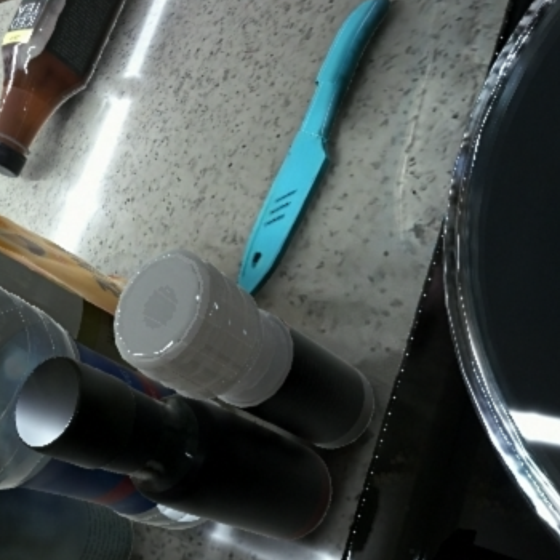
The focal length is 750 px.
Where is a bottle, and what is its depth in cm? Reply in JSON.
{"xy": [68, 12], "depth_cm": 61.4}
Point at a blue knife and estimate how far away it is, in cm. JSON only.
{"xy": [320, 104], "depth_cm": 44.5}
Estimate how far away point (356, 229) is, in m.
0.408
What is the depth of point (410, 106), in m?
0.415
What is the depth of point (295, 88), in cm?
48.0
